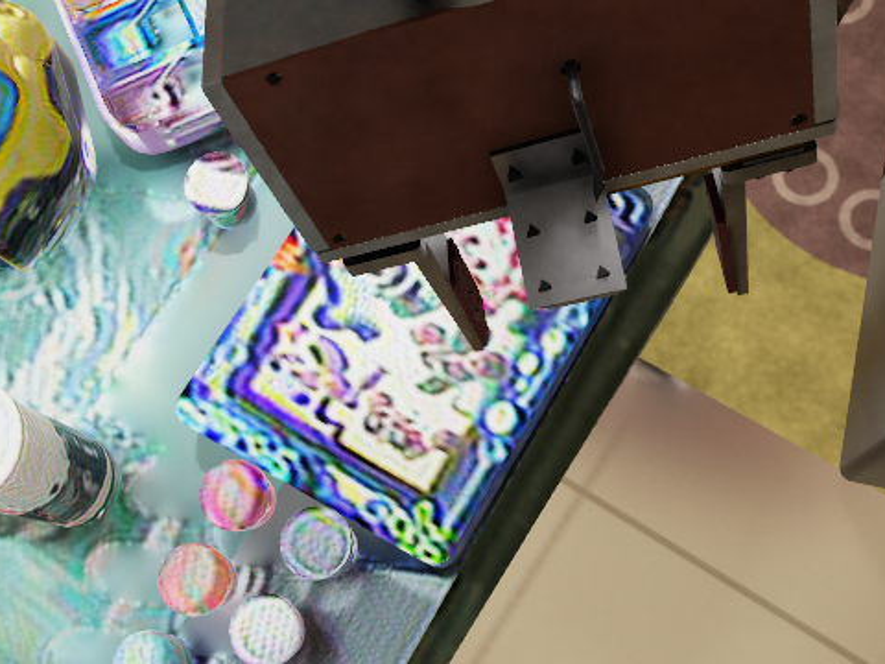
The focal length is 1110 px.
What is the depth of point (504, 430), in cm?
49.7
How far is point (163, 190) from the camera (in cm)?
60.2
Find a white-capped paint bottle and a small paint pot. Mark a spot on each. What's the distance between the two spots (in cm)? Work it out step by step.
White-capped paint bottle: at (83, 500), depth: about 52.5 cm
Small paint pot: at (220, 185), depth: about 55.9 cm
Difference across the image: about 16.5 cm
Depth difference = 55.9 - 52.5 = 3.4 cm
Total distance = sqrt(difference across the image^2 + depth difference^2) = sqrt(16.5^2 + 3.4^2) = 16.8 cm
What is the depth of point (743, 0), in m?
0.263
